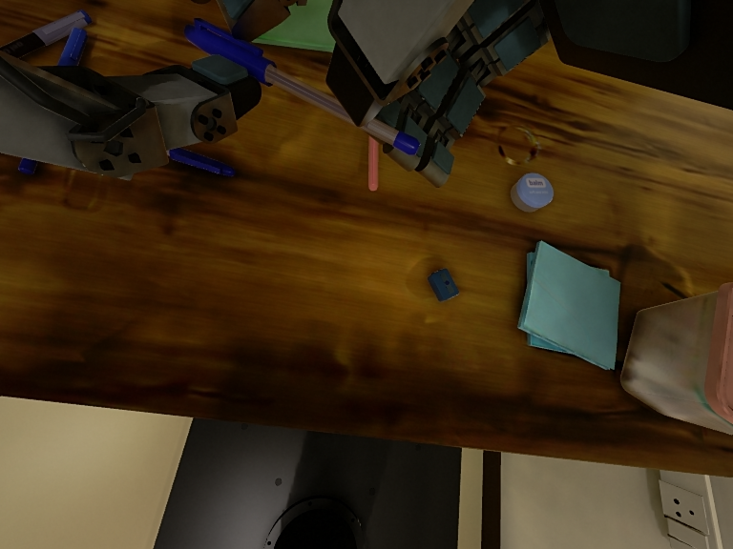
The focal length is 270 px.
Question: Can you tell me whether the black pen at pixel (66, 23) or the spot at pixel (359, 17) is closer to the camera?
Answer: Of the black pen at pixel (66, 23) and the spot at pixel (359, 17), nearest the camera position is the spot at pixel (359, 17).

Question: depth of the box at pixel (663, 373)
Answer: The camera is separated from the box at pixel (663, 373) by 22.1 cm.

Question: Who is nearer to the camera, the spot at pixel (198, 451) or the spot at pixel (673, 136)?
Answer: The nearer to the camera, of the spot at pixel (198, 451) and the spot at pixel (673, 136), is the spot at pixel (673, 136).

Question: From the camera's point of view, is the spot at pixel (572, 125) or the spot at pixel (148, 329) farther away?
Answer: Between the spot at pixel (572, 125) and the spot at pixel (148, 329), the one that lies farther from the camera is the spot at pixel (572, 125).

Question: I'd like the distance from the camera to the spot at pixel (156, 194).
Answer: Relative to the camera, the spot at pixel (156, 194) sits at a depth of 23.1 cm.

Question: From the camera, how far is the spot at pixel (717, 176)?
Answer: The spot at pixel (717, 176) lies at roughly 35.6 cm from the camera.

